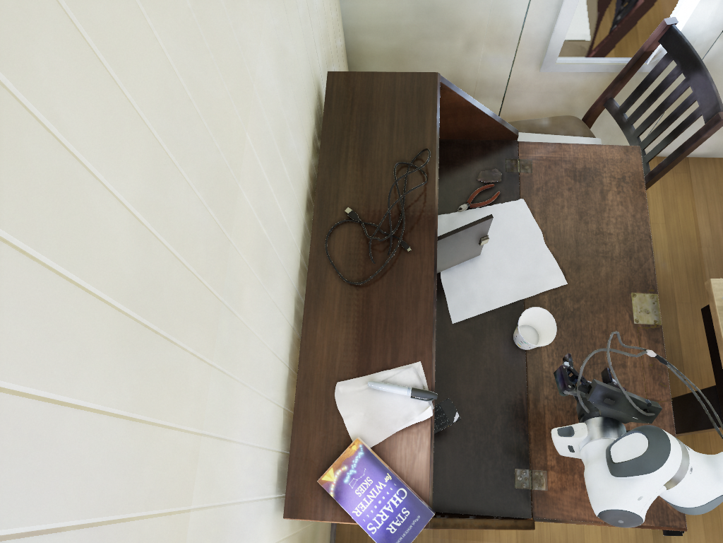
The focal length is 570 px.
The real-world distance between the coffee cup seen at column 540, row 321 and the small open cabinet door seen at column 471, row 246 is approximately 0.24 meters.
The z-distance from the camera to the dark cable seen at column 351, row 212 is 1.25 meters.
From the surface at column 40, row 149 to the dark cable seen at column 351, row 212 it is 0.91 meters.
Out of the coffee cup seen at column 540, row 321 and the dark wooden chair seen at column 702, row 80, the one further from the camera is the dark wooden chair.
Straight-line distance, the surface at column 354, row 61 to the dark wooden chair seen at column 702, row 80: 1.07 meters.
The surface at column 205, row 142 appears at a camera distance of 0.66 meters.
